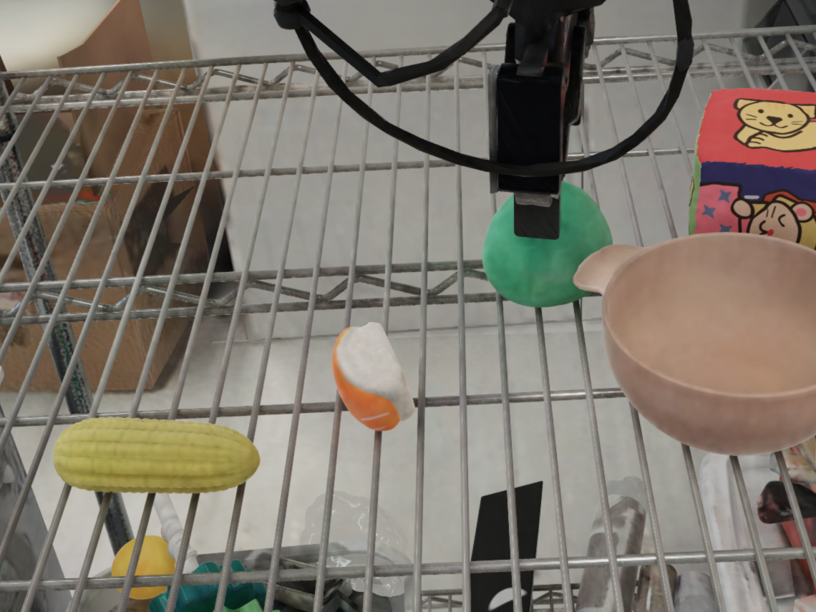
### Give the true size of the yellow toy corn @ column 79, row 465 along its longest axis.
9.2 cm

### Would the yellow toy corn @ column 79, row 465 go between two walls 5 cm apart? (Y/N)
Y

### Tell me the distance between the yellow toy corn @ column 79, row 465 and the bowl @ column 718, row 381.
29.5 cm

